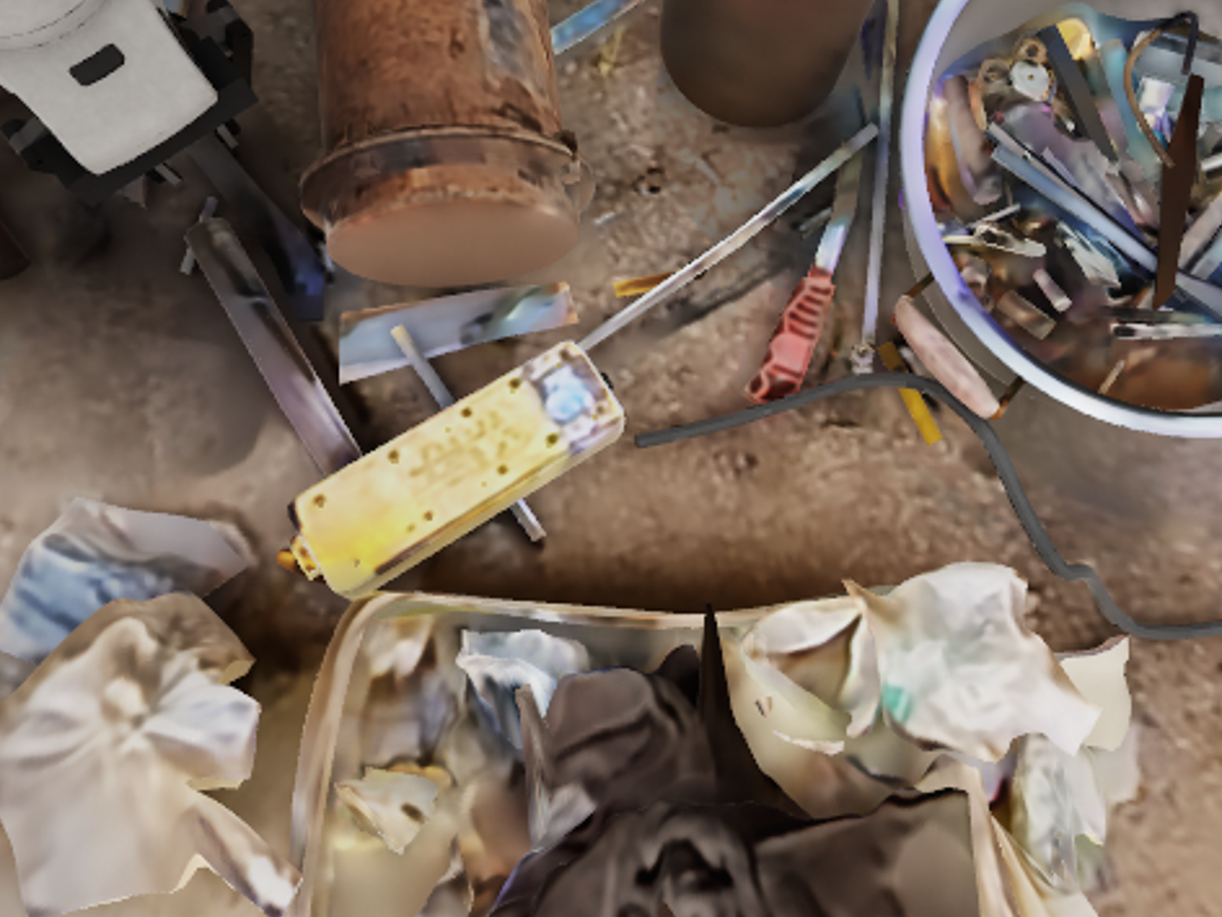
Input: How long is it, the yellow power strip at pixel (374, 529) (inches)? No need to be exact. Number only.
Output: 8
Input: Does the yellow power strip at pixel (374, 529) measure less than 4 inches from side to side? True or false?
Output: true
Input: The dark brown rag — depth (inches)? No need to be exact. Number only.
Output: 20
